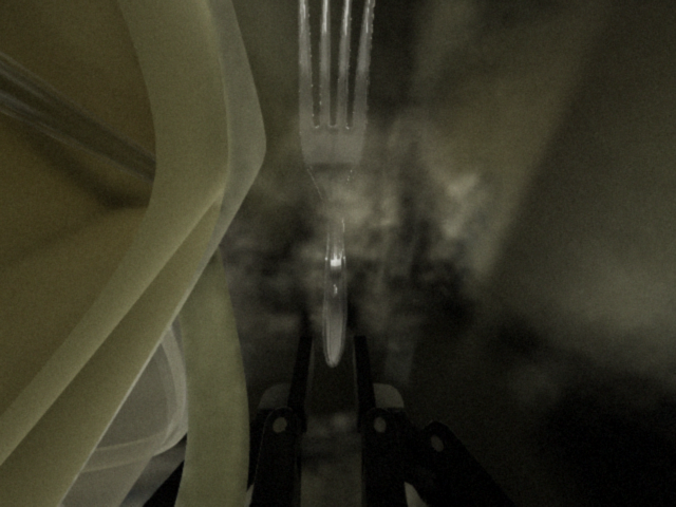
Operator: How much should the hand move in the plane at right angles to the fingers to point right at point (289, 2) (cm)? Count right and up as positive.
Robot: -1.2, 14.3
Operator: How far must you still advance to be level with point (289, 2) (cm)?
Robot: 0.5
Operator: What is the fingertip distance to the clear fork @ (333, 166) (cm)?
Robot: 9.7
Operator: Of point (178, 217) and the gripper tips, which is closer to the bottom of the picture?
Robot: the gripper tips
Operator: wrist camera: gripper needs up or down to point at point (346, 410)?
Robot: down
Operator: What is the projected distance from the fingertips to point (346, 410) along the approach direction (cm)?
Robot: 1.2
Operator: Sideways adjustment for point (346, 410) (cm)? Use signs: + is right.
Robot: 1.0
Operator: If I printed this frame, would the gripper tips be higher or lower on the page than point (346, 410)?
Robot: higher
